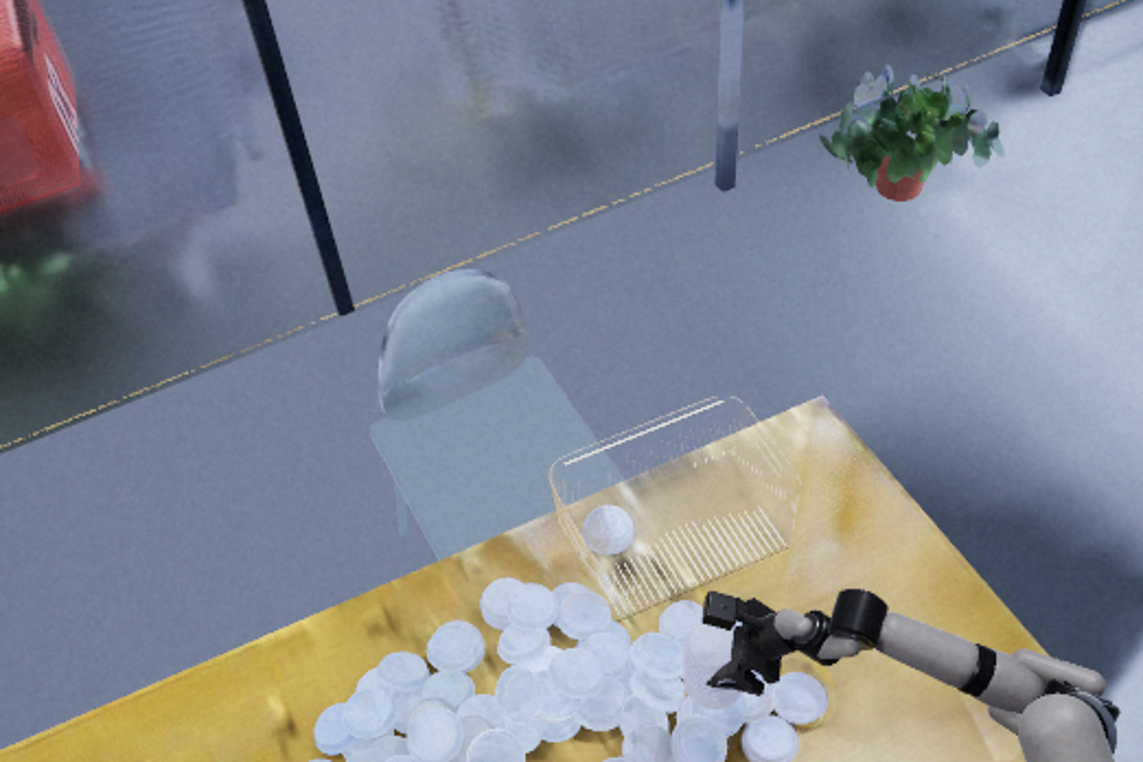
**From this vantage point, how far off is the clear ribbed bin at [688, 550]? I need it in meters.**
1.93 metres.

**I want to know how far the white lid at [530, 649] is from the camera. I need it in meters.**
1.96 metres.

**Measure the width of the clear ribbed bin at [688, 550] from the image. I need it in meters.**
0.37 metres.

